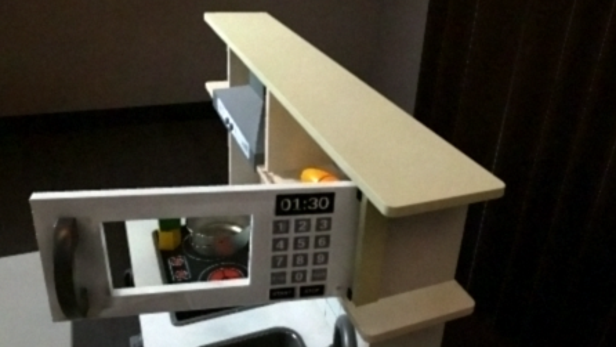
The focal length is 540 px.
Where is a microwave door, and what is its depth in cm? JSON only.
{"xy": [84, 246], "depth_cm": 43.9}
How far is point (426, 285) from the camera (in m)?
0.548
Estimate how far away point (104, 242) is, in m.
0.448
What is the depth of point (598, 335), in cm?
136.3
